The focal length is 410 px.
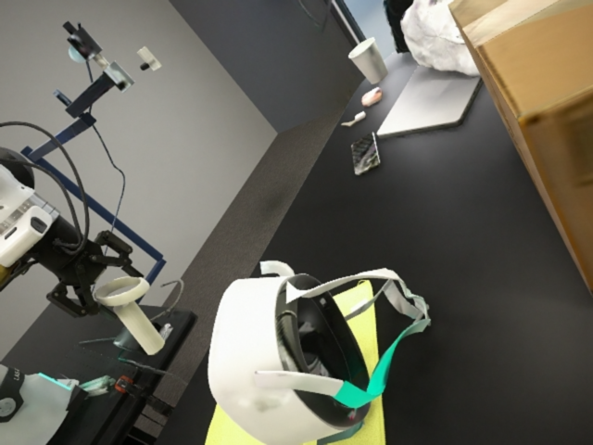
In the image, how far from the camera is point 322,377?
393 millimetres

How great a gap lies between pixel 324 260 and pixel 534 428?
0.446 metres

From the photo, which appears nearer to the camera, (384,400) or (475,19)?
(475,19)

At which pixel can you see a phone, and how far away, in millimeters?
[361,154], 954 millimeters

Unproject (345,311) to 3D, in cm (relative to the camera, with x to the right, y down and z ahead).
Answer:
(7.8, 14.3, 64.7)

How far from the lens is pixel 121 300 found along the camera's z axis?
0.661 meters

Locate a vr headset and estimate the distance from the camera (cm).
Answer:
[305, 348], 54.3 cm

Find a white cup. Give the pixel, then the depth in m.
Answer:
[363, 52], 1.143 m

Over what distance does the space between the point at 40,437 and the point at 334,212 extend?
2.462 ft

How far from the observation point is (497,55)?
0.379 m

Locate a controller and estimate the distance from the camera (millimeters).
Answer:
(136,324), 702 millimeters

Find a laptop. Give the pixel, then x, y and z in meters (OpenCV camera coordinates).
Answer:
[437,108], at (0.302, -0.245, 0.866)

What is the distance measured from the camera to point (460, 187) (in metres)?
0.680

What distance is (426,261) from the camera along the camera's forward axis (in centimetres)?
61.5

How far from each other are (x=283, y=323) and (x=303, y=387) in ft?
0.217

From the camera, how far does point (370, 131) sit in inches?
40.48

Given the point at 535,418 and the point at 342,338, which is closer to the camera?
the point at 535,418

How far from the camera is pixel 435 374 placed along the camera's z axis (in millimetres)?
486

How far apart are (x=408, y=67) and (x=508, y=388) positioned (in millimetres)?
955

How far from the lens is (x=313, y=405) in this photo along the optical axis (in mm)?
411

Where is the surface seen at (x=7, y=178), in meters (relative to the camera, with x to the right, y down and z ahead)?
(-0.411, -0.063, 0.577)

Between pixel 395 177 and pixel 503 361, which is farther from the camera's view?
pixel 395 177
